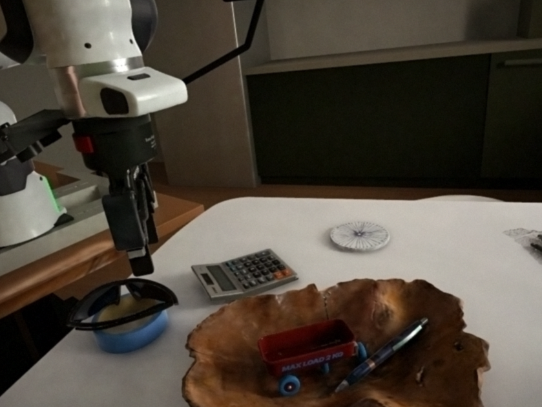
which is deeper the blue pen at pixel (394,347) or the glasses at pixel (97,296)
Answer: glasses
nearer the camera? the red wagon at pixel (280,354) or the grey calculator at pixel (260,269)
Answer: red wagon
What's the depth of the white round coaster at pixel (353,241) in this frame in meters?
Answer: 0.699
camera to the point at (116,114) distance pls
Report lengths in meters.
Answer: 0.362
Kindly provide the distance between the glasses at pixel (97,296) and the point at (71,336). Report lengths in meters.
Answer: 0.069
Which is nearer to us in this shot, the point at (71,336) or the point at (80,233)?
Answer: point at (71,336)
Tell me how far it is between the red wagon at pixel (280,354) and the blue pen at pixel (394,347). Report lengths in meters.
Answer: 0.121
